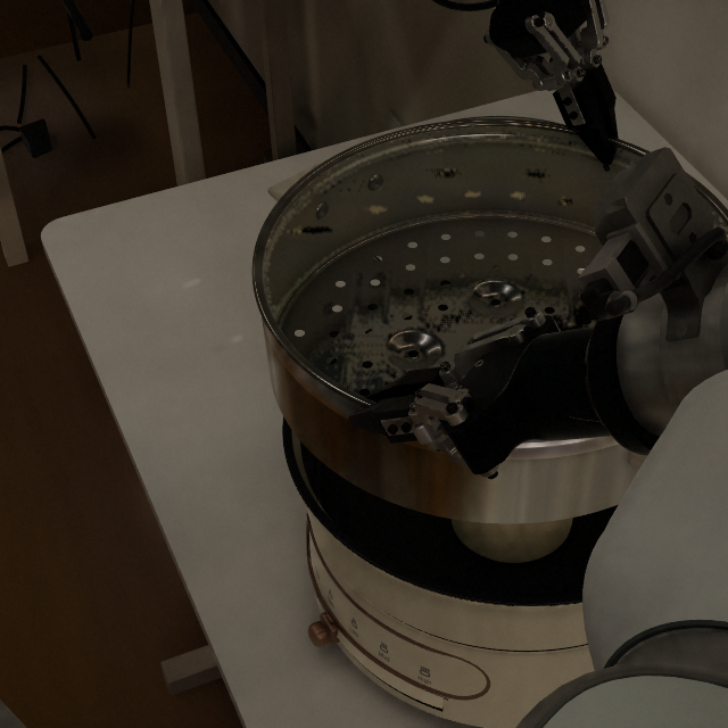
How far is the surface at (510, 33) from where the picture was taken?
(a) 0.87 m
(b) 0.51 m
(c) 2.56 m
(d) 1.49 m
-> (a) 0.87 m
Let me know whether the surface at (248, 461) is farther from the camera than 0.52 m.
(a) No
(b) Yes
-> (b) Yes
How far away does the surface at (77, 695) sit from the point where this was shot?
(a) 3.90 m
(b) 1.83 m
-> (b) 1.83 m
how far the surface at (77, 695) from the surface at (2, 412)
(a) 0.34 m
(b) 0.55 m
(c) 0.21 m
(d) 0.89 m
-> (b) 0.55 m
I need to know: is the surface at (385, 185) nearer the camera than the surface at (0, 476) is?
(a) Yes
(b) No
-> (a) Yes
